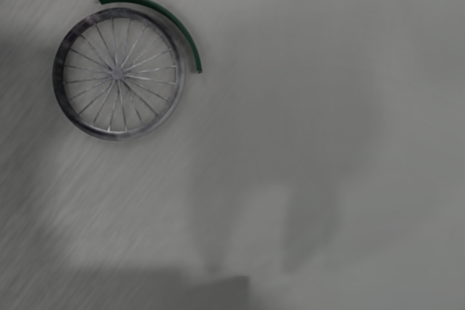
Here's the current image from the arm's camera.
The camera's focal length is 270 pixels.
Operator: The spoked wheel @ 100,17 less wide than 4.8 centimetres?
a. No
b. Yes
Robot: a
